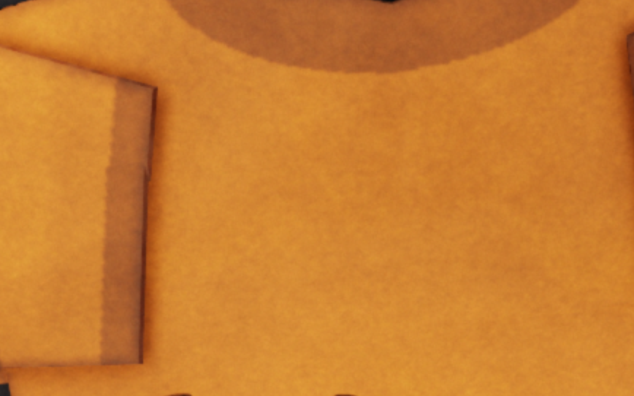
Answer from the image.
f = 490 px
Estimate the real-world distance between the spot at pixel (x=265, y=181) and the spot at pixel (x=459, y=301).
Just about 9.1 cm.

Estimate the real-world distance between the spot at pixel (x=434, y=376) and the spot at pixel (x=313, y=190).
Just about 9.2 cm.

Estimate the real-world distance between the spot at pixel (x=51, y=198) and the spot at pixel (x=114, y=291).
Just about 4.1 cm.

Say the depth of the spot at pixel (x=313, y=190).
Approximately 18.6 cm.

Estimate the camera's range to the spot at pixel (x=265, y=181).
Close to 18.4 cm.

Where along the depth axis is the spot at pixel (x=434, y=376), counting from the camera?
Looks like 20.0 cm.

